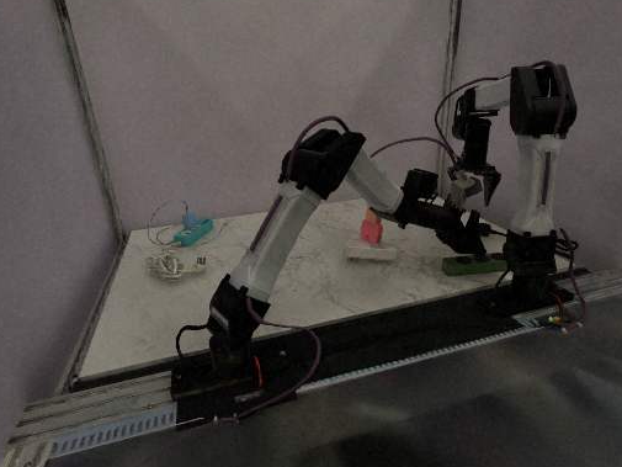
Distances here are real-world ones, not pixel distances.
I want to know how far pixel (228, 449) is from pixel (184, 286). Reply in plain English.

~48.8 cm

If you stretched a string from pixel (69, 414) straight to pixel (97, 341), how long would it be? Reply in plain English.

Around 17.3 cm, point to point.

Is the teal socket @ (201, 227) further away from the camera than pixel (590, 286)? Reply YES or NO.

YES

Okay, how far behind pixel (97, 341) does pixel (184, 286) sit? Reply in plain English.

The gap is 18.0 cm.

